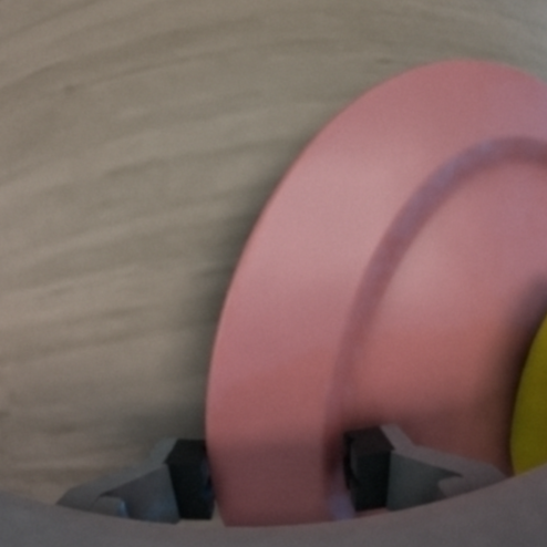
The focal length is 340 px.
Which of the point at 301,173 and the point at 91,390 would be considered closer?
the point at 301,173

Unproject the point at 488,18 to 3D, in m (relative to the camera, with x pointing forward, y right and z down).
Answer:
(0.135, 0.133, -0.160)

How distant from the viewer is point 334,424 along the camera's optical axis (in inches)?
3.25

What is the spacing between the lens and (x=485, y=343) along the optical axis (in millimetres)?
93

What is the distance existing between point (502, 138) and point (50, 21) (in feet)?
0.648

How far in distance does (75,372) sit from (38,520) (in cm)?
8.8

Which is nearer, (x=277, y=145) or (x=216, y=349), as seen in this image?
(x=216, y=349)

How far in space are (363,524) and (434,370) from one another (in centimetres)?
6.7

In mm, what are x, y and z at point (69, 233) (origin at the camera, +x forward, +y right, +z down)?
(107, -75, -16)

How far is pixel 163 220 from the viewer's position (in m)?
0.112

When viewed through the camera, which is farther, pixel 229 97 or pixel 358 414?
pixel 229 97

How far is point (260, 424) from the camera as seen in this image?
7.5 cm

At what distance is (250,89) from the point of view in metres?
0.116

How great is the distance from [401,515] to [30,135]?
162 millimetres

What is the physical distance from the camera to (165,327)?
0.369 ft

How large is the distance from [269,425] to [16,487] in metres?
0.138

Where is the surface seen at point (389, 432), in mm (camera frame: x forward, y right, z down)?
(76, 30, 41)

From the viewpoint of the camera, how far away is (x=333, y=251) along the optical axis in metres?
0.078

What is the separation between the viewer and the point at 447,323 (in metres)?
0.091

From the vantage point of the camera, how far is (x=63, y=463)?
0.106 meters

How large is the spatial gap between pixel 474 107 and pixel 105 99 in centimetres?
13.2
